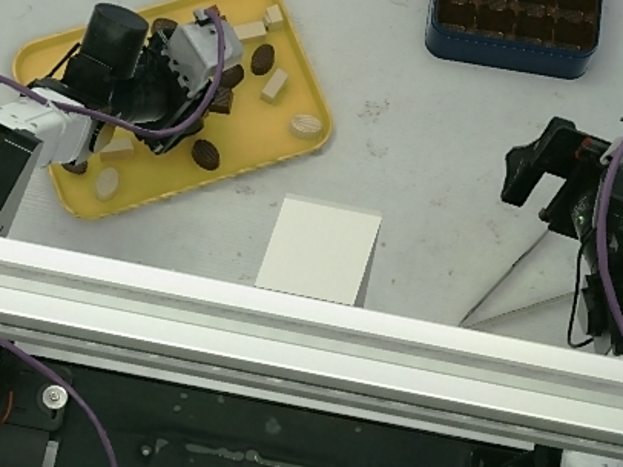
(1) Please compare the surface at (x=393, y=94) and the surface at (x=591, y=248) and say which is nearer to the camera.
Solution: surface at (x=591, y=248)
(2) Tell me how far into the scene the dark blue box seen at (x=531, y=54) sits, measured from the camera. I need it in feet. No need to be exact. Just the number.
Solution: 7
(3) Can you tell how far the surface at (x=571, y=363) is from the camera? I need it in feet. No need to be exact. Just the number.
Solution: 3
